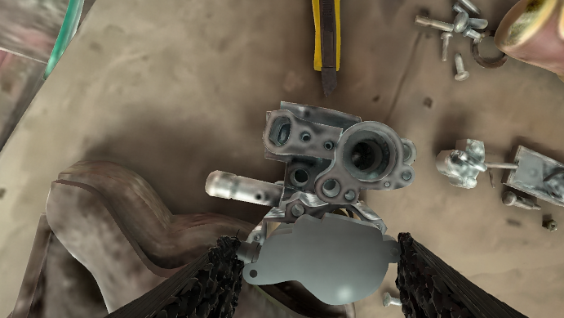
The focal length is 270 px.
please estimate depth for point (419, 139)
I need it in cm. 14.6 cm
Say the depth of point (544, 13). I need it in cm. 10.6 cm
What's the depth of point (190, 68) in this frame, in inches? 6.5 in
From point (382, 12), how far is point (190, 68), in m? 0.116 m
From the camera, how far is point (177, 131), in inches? 6.6 in
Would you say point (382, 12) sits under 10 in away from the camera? yes
